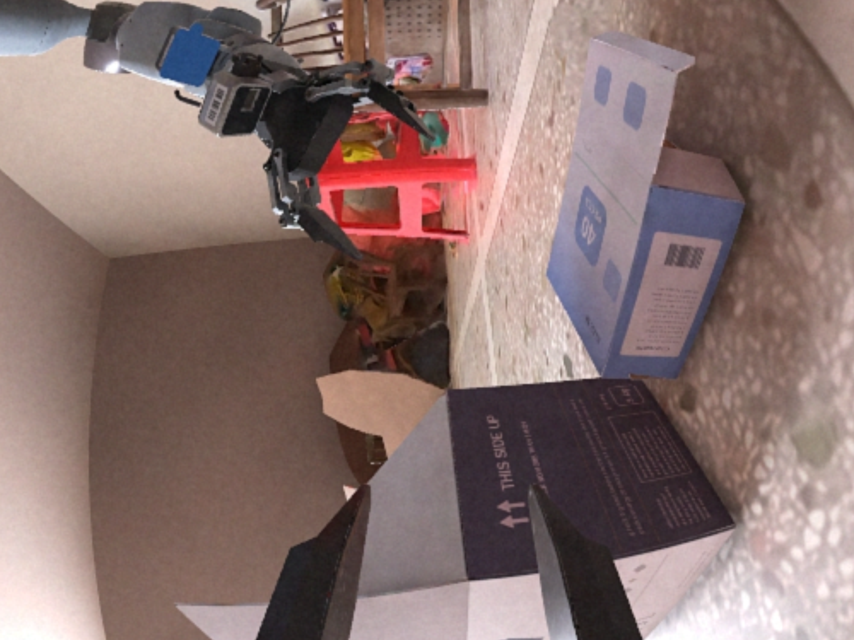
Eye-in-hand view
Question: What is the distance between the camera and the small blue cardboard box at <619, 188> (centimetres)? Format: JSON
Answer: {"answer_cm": 23.2}

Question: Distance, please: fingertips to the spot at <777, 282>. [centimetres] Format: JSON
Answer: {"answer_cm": 18.2}

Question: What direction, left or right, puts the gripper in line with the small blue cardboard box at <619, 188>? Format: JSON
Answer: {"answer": "right"}

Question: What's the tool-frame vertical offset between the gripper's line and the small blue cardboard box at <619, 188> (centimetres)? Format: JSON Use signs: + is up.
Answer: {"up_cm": 8.0}

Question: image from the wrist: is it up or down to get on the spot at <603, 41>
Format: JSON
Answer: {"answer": "up"}

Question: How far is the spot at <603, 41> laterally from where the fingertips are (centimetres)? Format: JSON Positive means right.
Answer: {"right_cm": 9.1}

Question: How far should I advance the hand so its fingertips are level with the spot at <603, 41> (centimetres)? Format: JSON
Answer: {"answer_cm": 16.3}

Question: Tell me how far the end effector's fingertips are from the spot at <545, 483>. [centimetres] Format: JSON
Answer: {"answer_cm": 14.7}

